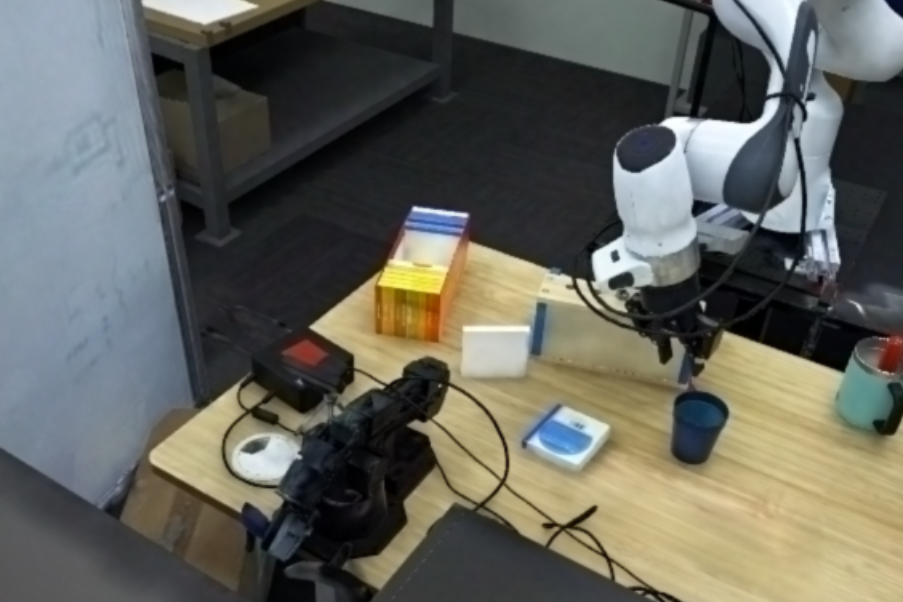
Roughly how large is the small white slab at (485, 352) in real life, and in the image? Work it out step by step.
Physical size ≈ 10.2 cm
Edges: (461, 352), (527, 352)
Apparent size = 527 - 461 = 66 px
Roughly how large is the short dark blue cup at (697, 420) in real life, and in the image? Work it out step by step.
Physical size ≈ 10.4 cm
Edges: (683, 462), (707, 392)
Apparent size = sqrt((707 - 683)^2 + (462 - 392)^2) = 74 px
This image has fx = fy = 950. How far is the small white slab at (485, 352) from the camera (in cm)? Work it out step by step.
Depth = focal length * physical size / apparent size = 950 * 10.2 / 66 = 146.8 cm
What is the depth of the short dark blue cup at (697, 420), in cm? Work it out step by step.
Depth = focal length * physical size / apparent size = 950 * 10.4 / 74 = 133.5 cm
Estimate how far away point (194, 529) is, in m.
1.893
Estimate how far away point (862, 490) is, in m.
1.307
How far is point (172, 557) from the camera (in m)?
0.659
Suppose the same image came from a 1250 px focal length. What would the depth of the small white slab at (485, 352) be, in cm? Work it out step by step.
Depth = focal length * physical size / apparent size = 1250 * 10.2 / 66 = 193.2 cm
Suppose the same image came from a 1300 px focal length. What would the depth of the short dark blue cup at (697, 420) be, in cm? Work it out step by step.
Depth = focal length * physical size / apparent size = 1300 * 10.4 / 74 = 182.7 cm
